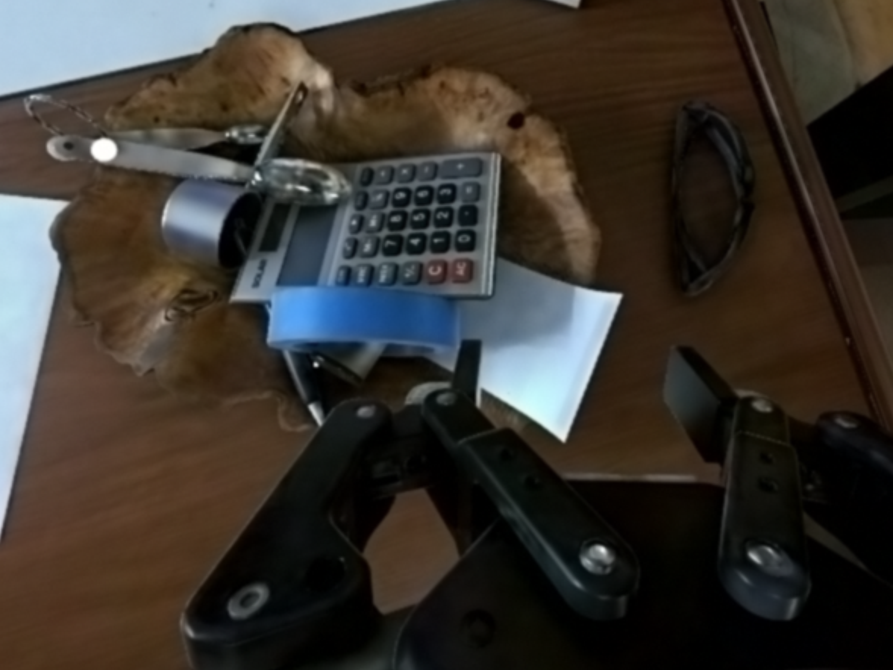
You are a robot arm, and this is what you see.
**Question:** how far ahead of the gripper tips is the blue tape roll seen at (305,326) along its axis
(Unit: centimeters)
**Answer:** Roughly 4.0 centimeters.

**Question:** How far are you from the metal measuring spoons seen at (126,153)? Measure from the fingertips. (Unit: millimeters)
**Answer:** Roughly 260 millimeters.

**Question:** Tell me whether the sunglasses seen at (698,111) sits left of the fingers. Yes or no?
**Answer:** No.

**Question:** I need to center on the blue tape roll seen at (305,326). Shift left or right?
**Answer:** Left.

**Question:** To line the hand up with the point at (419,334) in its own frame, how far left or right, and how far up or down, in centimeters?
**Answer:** 6.5 centimeters to the left, 1.1 centimeters down.

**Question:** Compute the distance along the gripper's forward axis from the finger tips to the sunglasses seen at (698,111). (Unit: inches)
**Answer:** Roughly 7.2 inches.

